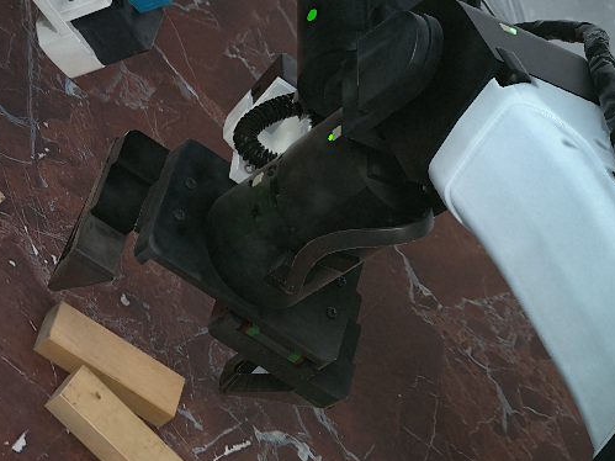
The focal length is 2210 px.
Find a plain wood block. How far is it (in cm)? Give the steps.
Position in the image: (130, 381)
Edge pixels: (43, 322), (177, 405)
Size in the image = √((177 - 43)² + (405 - 322)²) = 158 px
Physical size ≈ 7.7 cm
Depth = focal length × physical size / size in the image = 2210 × 7.7 / 158 = 107.7 cm
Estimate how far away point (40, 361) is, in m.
1.053
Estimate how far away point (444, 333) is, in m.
1.236
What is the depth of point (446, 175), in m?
0.811
